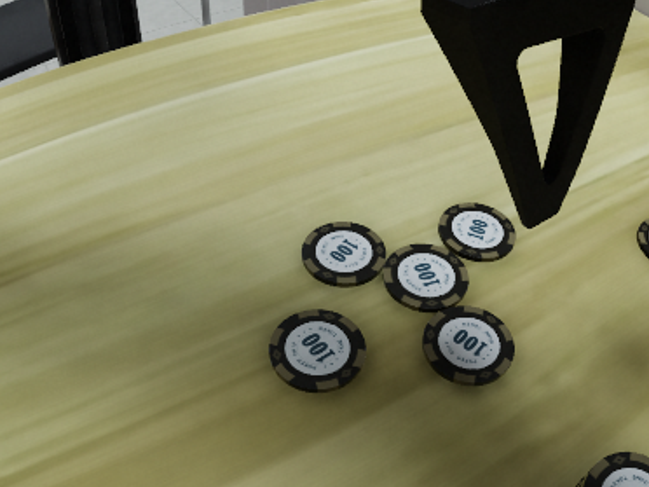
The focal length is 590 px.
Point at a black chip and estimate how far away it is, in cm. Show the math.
Location: (318, 353)
Opposite edges: (268, 350), (365, 350)
Apparent size = 365 − 268 = 97 px
Actual size ≈ 4.0 cm
Distance from the camera = focal length × actual size / apparent size = 590 × 4.0 / 97 = 24.3 cm
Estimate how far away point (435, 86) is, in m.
0.40
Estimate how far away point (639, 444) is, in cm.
21.7
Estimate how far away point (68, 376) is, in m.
0.23
